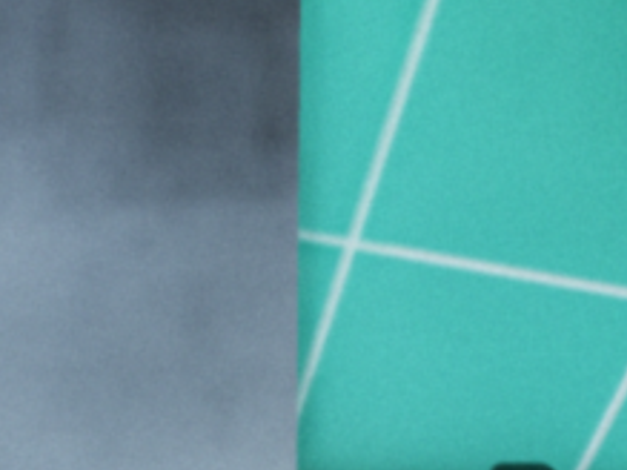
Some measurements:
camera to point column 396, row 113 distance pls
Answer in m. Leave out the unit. 0.094
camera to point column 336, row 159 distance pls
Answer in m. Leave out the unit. 0.096
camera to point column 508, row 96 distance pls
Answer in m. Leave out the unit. 0.094
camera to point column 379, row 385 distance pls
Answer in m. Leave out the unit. 0.109
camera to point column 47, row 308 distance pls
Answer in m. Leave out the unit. 0.100
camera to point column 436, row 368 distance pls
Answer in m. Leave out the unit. 0.108
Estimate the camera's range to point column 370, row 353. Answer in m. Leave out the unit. 0.107
